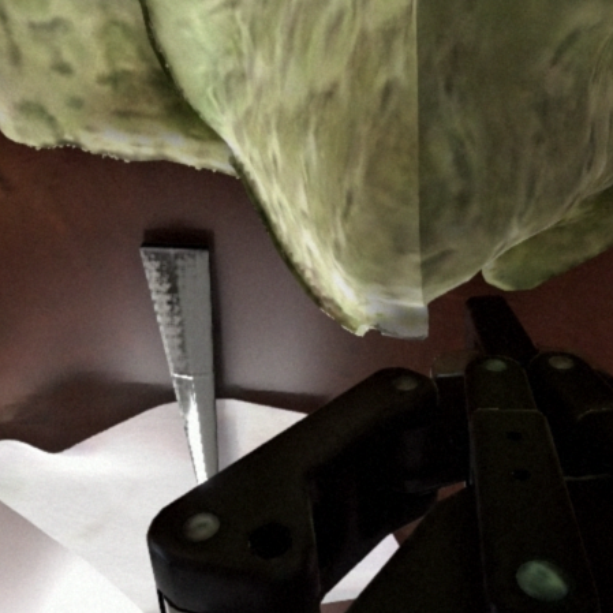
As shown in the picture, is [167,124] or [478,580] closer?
[478,580]

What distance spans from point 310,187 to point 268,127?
16 millimetres

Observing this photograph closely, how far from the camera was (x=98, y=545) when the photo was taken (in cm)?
28.7

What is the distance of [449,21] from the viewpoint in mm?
74

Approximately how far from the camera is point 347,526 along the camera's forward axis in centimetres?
10.9

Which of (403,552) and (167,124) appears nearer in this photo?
(403,552)

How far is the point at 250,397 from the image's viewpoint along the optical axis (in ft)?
0.705

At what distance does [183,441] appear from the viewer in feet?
0.753

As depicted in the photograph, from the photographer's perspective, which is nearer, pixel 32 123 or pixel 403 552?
pixel 403 552

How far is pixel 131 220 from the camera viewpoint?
165 millimetres

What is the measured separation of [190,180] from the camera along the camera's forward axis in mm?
155

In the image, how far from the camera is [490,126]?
82mm

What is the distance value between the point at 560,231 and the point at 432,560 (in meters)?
0.073

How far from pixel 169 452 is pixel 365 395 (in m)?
0.137

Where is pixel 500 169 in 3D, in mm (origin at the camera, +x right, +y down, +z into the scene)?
(26, -19, 83)

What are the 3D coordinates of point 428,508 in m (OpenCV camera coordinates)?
(0.024, 0.039, 0.124)

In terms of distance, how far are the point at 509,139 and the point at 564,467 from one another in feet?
0.237
